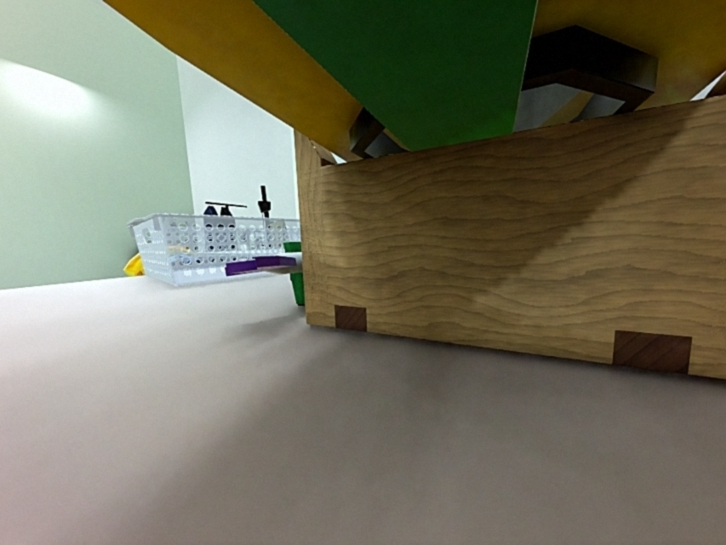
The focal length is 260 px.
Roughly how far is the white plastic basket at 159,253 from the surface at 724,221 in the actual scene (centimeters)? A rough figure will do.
41
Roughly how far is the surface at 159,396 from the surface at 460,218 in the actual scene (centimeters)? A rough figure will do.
11
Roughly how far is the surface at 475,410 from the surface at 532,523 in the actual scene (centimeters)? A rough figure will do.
3
